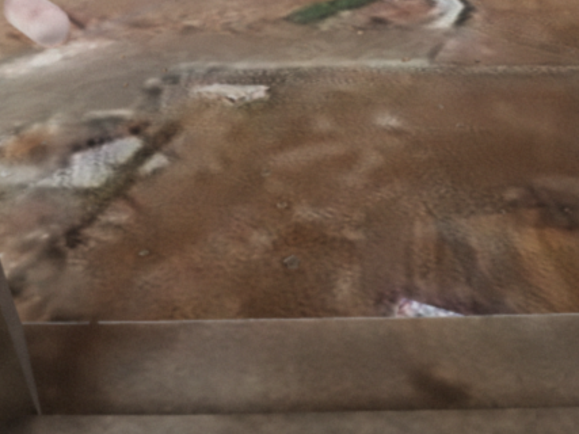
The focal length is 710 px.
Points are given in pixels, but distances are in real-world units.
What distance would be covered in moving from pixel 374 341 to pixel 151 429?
0.068 meters

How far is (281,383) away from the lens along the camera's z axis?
18.2cm

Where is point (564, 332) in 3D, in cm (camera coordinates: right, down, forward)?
(7.5, 3.2, 19.7)

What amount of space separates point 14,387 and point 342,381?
0.079 meters

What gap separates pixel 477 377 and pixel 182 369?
0.076 meters

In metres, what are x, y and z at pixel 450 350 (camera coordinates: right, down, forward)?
(0.043, 0.035, 0.192)

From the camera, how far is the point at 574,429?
15.4cm

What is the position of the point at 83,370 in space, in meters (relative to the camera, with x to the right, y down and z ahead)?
(-0.054, 0.040, 0.185)

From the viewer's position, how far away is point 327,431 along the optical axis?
15.3 cm

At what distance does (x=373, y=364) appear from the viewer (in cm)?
18.7

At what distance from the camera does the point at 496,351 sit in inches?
7.53

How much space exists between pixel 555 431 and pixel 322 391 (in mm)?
55

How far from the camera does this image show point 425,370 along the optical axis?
0.608 ft

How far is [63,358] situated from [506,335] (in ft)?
0.392

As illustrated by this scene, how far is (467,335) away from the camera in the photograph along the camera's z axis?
0.197m

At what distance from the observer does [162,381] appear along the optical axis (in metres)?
0.182

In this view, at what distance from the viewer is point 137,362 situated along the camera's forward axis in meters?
0.187
